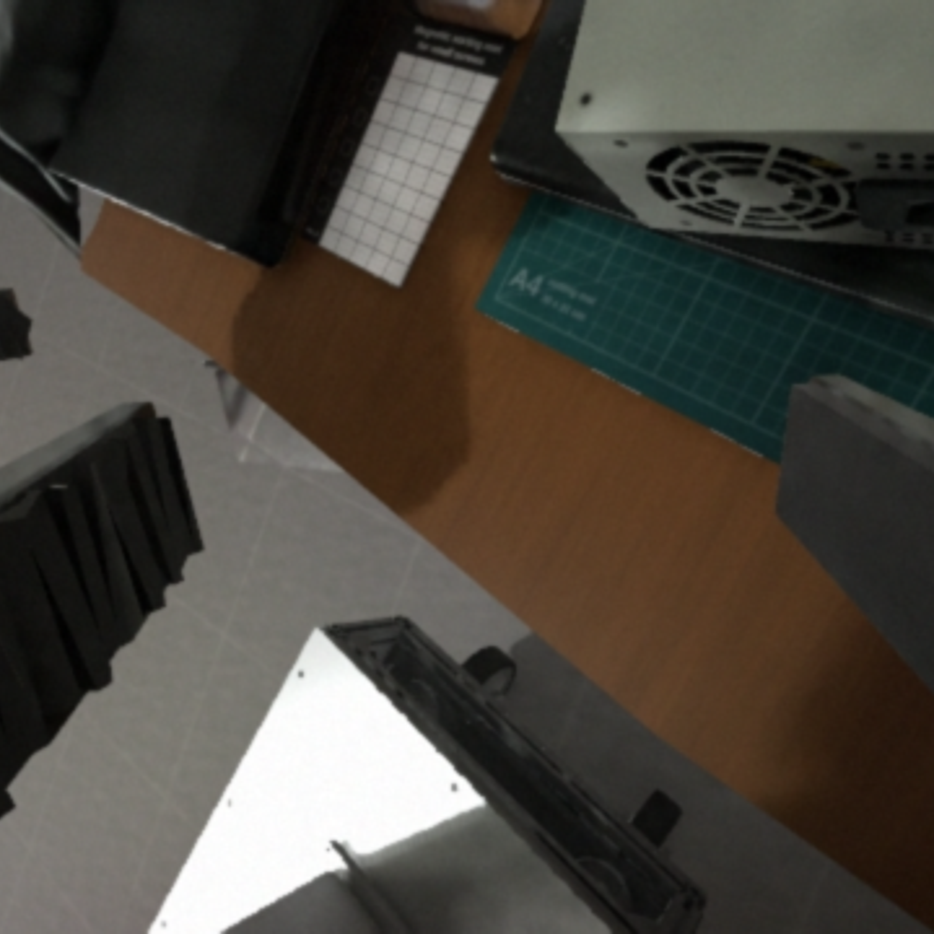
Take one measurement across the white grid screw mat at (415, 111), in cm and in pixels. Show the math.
Actual span ~ 15.0 cm
Edges: (347, 261), (455, 26)
Apparent span = sqrt((455 - 347)**2 + (261 - 26)**2) = 259 px
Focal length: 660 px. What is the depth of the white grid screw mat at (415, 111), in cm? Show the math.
Depth = focal length * actual span / apparent span = 660 * 15.0 / 259 = 38.2 cm
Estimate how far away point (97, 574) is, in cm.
6.5
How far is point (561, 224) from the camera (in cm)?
34.0
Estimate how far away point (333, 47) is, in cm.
39.3
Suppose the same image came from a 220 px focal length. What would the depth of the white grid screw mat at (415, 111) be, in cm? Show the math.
Depth = focal length * actual span / apparent span = 220 * 15.0 / 259 = 12.7 cm
